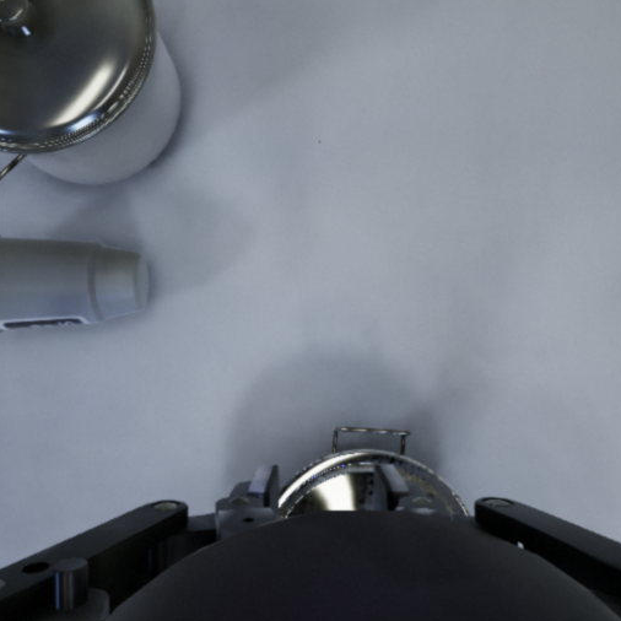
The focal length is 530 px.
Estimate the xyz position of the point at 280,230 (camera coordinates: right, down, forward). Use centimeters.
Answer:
(-1.5, -4.1, 27.2)

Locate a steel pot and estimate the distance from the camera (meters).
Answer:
[368,431], 0.223 meters

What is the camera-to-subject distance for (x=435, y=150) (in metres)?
0.275

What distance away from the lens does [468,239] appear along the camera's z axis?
0.892ft

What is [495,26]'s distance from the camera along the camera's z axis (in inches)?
11.01

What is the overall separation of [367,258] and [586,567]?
0.187m

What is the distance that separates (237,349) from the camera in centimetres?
26.7

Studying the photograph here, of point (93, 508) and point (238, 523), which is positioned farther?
point (93, 508)

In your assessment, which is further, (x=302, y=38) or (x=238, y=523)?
(x=302, y=38)

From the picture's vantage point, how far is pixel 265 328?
26.8cm

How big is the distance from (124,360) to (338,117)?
0.167 metres

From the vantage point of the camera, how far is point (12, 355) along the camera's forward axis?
26.6 cm

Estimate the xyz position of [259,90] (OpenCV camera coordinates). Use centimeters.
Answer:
(-2.7, -11.5, 27.7)

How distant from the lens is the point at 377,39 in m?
0.279

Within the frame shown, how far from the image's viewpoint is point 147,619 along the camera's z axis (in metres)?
0.043

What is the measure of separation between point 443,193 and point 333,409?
0.125 meters

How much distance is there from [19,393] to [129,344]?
0.060 m

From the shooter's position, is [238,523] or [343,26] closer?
[238,523]
